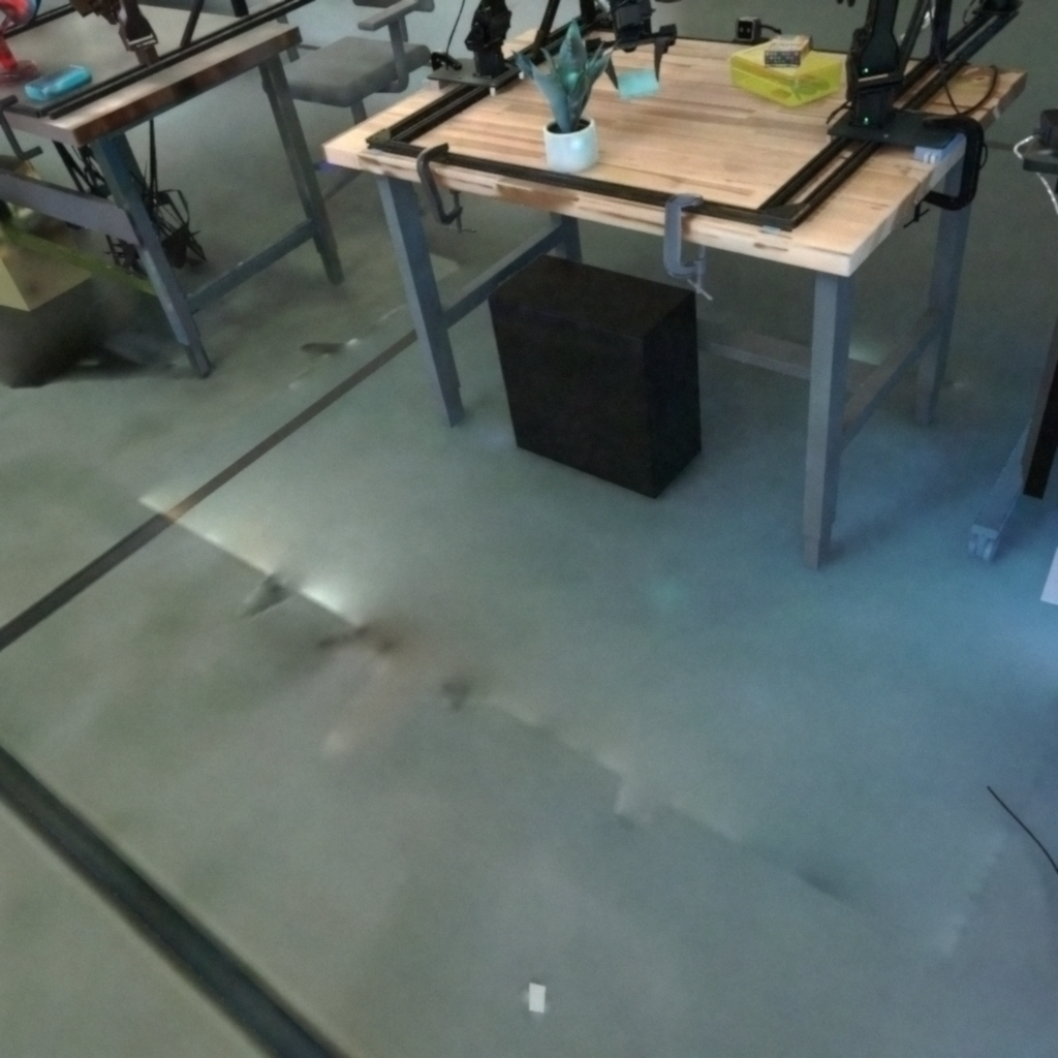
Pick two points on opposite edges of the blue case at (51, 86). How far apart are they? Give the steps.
Real size ≈ 17.4 cm
Edge pixels: (29, 96), (88, 70)
Apparent size = √((88 − 29)² + (96 − 70)²) = 64 px
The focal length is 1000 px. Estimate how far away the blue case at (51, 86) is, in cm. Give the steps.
Distance from the camera = focal length × real size / apparent size = 1000 × 17.4 / 64 = 271.9 cm
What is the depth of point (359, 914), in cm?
176.3
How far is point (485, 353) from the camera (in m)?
3.013
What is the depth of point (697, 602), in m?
2.172
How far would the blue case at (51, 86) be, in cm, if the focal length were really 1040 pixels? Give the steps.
Distance from the camera = focal length × real size / apparent size = 1040 × 17.4 / 64 = 282.8 cm
